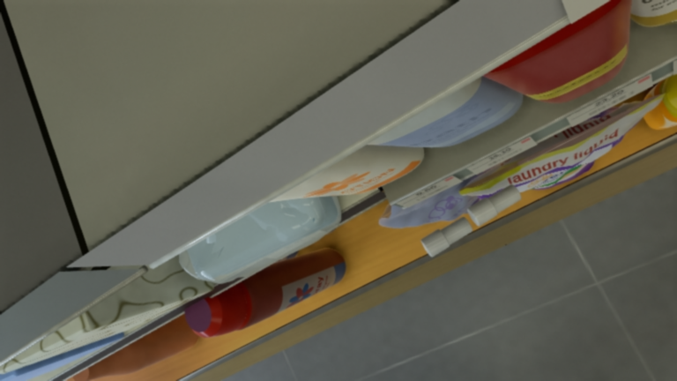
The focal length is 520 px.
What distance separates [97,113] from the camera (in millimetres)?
172

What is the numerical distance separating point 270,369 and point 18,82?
976 millimetres

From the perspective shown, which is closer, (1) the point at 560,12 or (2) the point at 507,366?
(1) the point at 560,12

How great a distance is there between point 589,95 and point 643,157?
0.34m

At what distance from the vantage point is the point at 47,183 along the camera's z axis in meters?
0.19

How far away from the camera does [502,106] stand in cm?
31.6

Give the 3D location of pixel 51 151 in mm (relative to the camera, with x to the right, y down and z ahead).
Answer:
(-116, -16, 209)

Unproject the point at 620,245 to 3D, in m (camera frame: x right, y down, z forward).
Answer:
(0.418, 0.082, 0.771)

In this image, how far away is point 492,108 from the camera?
0.30 metres

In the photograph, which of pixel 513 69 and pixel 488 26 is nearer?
pixel 488 26

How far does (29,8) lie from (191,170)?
9.6 cm

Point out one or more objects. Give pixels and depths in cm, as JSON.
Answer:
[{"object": "red cylindrical container", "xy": [318, 265], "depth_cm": 73.2}]

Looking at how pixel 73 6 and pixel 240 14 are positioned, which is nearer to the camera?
pixel 240 14

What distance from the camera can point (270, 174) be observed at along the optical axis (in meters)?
0.15

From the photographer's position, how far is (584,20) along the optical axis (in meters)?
0.19

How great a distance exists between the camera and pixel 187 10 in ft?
0.49

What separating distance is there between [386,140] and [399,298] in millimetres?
703

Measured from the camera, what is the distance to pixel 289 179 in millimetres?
160
